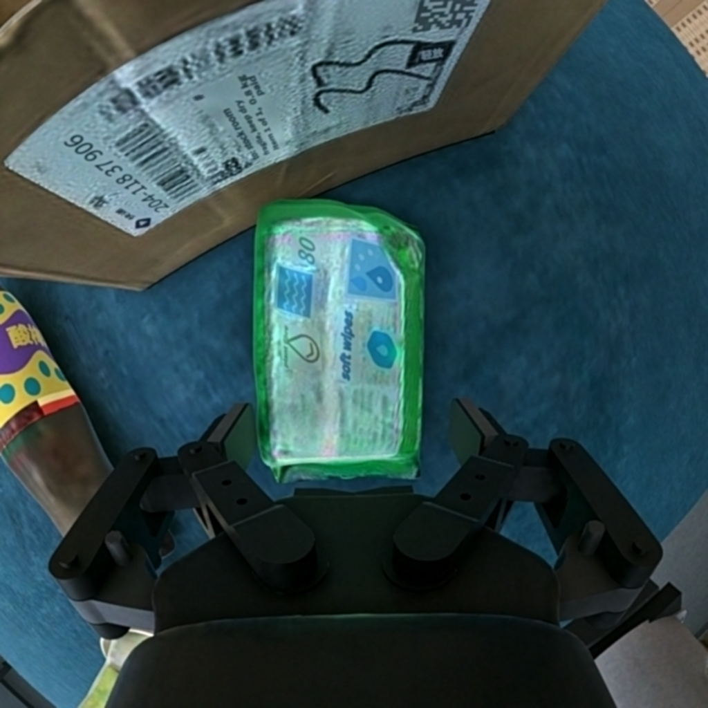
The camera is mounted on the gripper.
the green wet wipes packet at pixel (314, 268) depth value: 139 mm
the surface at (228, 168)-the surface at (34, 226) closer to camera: The surface at (34, 226)
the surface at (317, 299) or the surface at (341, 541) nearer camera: The surface at (341, 541)
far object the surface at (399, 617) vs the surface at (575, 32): The surface at (575, 32)
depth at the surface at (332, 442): 147 mm
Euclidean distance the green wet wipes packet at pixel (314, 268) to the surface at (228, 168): 53 mm
